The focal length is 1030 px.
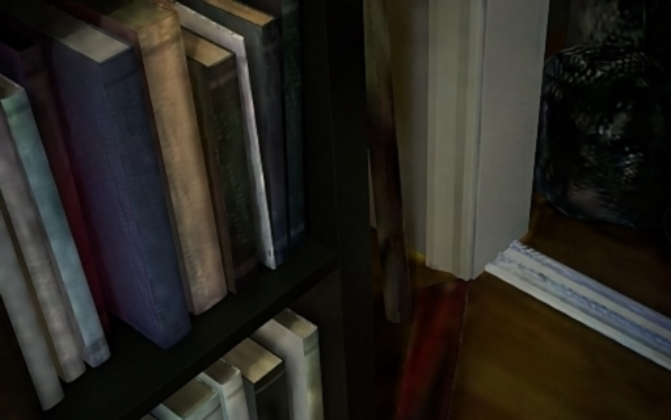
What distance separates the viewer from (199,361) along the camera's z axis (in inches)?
28.62

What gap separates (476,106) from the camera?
1.172 meters

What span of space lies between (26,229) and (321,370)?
367mm

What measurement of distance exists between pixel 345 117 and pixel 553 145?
66.3 centimetres

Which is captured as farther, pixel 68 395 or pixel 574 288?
pixel 574 288

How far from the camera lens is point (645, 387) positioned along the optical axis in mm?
1189

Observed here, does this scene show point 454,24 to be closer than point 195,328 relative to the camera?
No

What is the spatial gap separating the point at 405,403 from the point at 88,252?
525 millimetres

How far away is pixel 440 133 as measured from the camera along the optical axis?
1221mm

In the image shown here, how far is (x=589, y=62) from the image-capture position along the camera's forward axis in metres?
1.303

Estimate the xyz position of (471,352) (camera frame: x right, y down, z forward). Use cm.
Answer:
(16.4, 17.2, 124.3)

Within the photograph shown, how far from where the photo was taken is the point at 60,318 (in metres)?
0.679

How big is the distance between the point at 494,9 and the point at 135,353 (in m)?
0.584

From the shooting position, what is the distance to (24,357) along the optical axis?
65.9cm

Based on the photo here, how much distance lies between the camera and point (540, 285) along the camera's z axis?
132.4cm

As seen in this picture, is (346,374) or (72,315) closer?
(72,315)

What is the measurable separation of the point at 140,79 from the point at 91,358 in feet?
0.710

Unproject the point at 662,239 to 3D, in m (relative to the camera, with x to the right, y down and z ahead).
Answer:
(0.442, 0.040, 1.388)

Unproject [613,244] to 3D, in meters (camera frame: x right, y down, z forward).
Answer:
(0.375, 0.047, 1.384)

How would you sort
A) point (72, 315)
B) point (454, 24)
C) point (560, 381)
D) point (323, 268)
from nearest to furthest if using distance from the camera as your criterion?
point (72, 315)
point (323, 268)
point (454, 24)
point (560, 381)

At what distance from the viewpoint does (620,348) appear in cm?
123.8

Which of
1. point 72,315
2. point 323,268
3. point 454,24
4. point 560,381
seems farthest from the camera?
point 560,381

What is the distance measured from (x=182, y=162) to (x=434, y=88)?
22.24 inches
